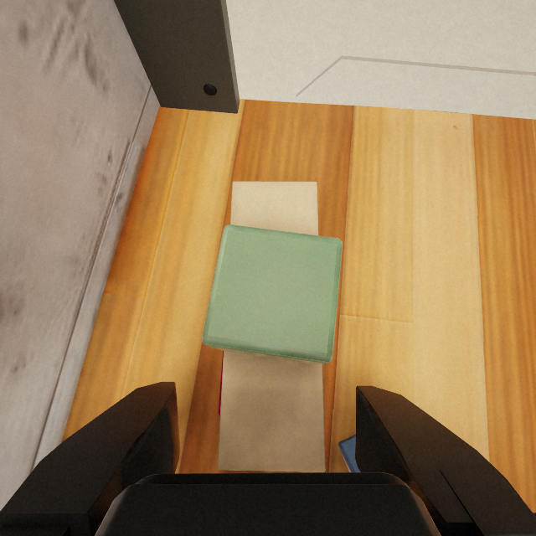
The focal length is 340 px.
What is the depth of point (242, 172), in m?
0.169
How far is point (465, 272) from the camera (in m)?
0.152
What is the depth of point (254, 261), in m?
0.078
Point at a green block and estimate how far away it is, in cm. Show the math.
Pixel: (277, 311)
Opposite edges: (265, 357), (282, 231)
Span in the image = sqrt((282 - 265)**2 + (357 - 231)**2) = 127 px
Actual span ~ 2.9 cm
Distance from the camera = focal length * actual span / span in the image = 340 * 2.9 / 127 = 7.8 cm
